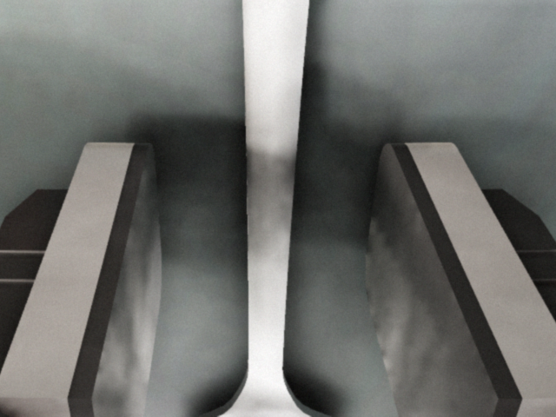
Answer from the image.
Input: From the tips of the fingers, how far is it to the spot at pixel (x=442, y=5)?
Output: 3.1 centimeters.
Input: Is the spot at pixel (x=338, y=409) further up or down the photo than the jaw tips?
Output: Down.
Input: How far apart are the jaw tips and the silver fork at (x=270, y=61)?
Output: 2.0 centimeters.
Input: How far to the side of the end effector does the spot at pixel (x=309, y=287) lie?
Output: 0.7 centimeters to the right.
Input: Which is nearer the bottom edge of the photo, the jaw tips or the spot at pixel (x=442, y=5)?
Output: The jaw tips.
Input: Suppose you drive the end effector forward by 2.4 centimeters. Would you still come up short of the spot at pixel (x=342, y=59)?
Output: No.
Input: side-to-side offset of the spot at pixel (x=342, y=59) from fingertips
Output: 0.8 centimeters to the right.
